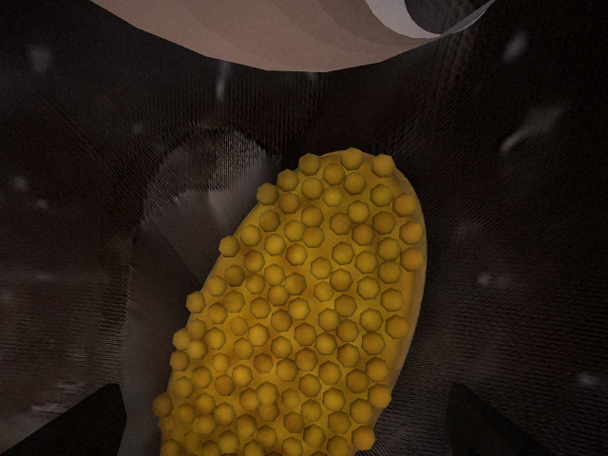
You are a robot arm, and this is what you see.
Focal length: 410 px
Depth-wise, how much farther is point [316, 101] than the yellow scrub brush located at [268, 325]? -> 2.6 cm.
Between point [330, 413] and point [9, 92], which is nearer the lens? -> Point [330, 413].
Need depth of point [492, 68] from the camera. -> 12.2 cm.
Which one is closer up, point [293, 314] or point [435, 244]? -> Point [293, 314].
Checking: how far is point [524, 407] from my camera right now? -> 13.0 cm.
how far away is the yellow scrub brush located at [268, 325] from point [435, 244] -> 6.3 cm.
